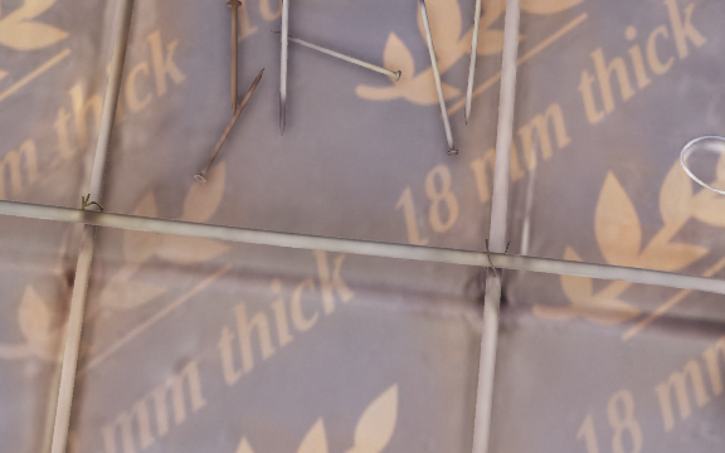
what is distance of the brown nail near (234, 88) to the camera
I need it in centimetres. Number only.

98.0

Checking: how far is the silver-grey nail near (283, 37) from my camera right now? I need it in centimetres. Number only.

98.4

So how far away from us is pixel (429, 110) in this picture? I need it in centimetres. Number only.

97.5

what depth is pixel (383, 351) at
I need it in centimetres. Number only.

93.7

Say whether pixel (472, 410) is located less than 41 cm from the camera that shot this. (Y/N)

N

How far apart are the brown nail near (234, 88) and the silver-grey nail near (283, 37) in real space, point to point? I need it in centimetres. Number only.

4.6

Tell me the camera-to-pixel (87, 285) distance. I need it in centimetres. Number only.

94.5

